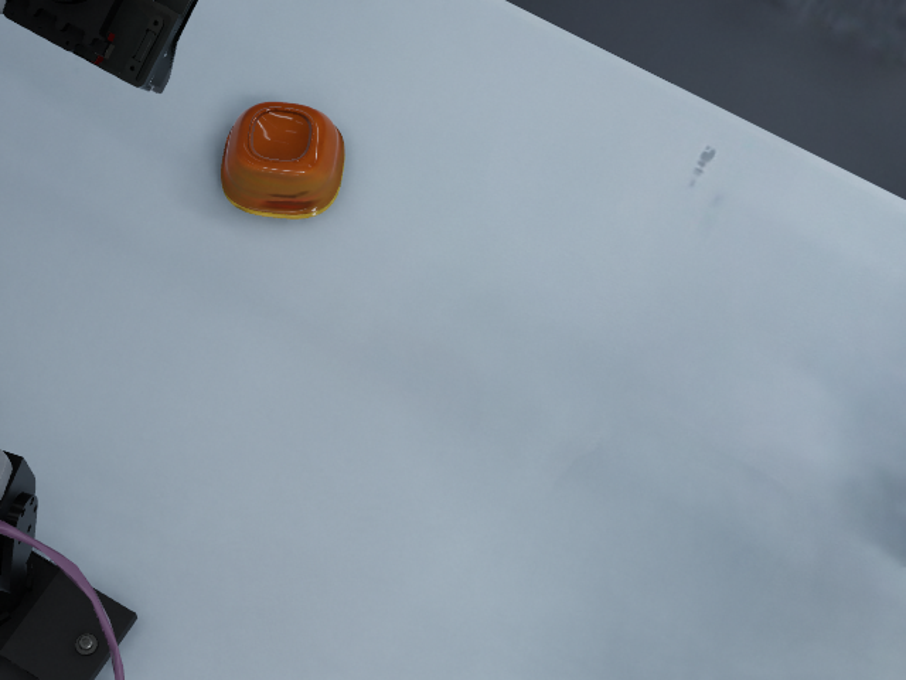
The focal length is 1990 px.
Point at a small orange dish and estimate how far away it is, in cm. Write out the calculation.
Location: (271, 157)
Opposite edges: (223, 149), (343, 167)
Apparent span = √((343 − 223)² + (167 − 149)²) = 121 px
Physical span ≈ 9.6 cm
Distance from the camera = focal length × physical span / apparent span = 1990 × 9.6 / 121 = 157.9 cm
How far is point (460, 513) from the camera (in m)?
1.467
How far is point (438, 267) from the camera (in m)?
1.560
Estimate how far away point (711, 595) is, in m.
1.446
